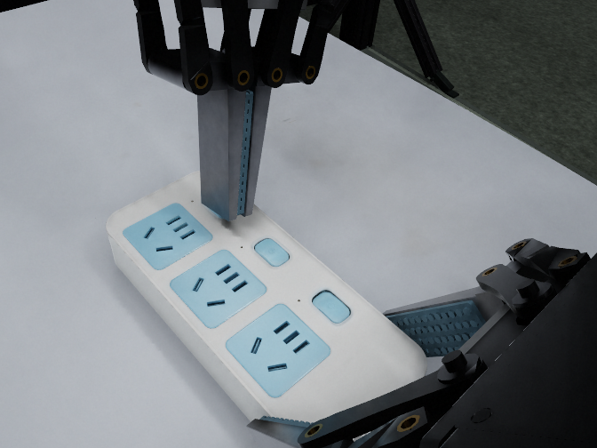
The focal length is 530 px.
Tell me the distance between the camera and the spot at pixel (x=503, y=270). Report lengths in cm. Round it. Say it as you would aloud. eighteen centimetres
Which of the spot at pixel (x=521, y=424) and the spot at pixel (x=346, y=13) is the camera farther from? the spot at pixel (x=346, y=13)
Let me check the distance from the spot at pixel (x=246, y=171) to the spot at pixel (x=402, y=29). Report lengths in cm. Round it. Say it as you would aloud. one hundred eighty-one centimetres
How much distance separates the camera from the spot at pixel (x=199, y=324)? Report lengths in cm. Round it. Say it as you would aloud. twenty-three centimetres
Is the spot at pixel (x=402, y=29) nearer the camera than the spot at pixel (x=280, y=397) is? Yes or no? no
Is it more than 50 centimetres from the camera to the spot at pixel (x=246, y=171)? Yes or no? no
